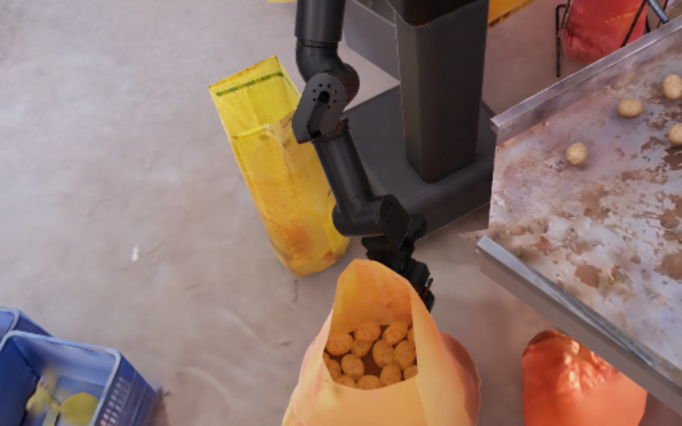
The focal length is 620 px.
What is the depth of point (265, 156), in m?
1.47
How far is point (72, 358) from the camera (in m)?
1.69
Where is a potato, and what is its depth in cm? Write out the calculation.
Pixel: (669, 84)
Edge pixels: (672, 74), (672, 100)
Size in the image = 100 - 74 = 26 px
True size ≈ 5.2 cm
Distance = focal length · true size / size in the image = 620 · 5.2 / 26 = 124.0 cm
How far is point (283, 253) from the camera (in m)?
1.83
